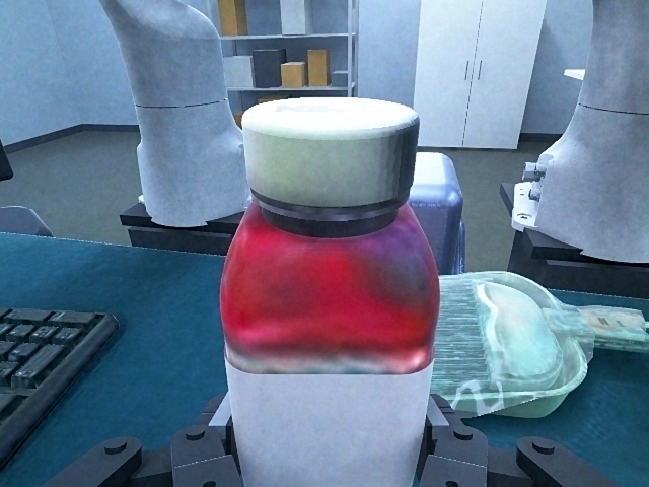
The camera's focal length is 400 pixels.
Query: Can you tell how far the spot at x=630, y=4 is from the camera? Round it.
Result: 34cm.
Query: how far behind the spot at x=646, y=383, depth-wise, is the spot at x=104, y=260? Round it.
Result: 17cm.
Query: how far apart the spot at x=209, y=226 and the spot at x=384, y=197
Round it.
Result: 44cm.
